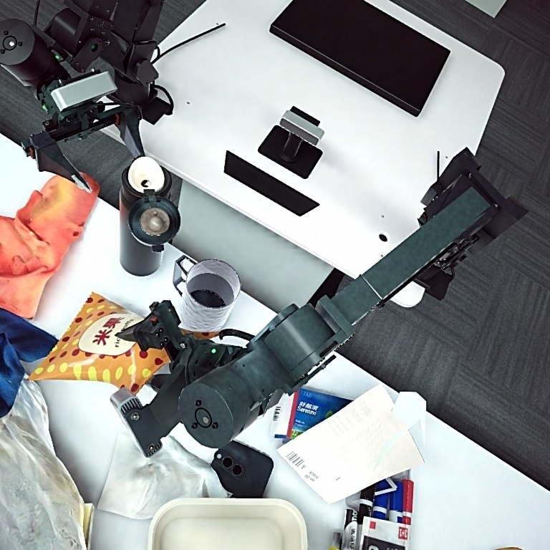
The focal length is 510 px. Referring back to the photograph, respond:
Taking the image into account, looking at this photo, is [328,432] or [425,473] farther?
[425,473]

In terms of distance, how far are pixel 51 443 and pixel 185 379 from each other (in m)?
0.243

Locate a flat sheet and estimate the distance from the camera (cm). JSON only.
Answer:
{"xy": [327, 460], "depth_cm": 70.8}

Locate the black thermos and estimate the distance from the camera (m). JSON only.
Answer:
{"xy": [141, 212], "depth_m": 0.623}

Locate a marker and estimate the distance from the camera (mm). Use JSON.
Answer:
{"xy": [346, 540], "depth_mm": 683}

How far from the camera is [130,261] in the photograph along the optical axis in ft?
2.492

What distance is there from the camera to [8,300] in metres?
0.721

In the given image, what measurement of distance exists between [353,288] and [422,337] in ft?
4.604

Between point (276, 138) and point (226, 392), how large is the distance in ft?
2.182

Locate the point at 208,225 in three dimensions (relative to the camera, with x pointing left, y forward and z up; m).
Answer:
(0.167, 1.280, 0.124)

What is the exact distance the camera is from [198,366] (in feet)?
1.732

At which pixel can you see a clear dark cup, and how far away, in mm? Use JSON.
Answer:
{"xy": [203, 286], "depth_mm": 750}

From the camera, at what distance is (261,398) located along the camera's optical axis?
45.1 cm

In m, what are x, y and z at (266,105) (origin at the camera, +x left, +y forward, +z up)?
(0.018, 1.030, 0.341)

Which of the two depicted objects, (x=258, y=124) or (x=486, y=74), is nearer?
(x=258, y=124)

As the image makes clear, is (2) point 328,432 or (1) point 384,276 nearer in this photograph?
(1) point 384,276

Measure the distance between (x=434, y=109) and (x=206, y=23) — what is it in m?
0.537

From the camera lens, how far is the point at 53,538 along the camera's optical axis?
0.524 metres

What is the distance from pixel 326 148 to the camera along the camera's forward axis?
3.346ft

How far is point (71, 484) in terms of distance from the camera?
58.6 centimetres

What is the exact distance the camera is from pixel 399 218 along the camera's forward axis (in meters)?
0.988
